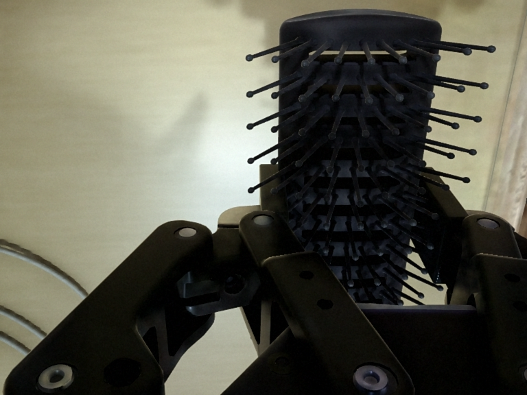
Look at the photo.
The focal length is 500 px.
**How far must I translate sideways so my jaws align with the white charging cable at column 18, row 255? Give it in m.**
Left: 0.151 meters.

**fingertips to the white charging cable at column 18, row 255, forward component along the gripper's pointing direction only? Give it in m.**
0.064 meters.

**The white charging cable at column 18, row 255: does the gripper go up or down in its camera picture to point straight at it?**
Down.

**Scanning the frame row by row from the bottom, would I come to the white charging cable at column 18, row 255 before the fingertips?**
Yes.

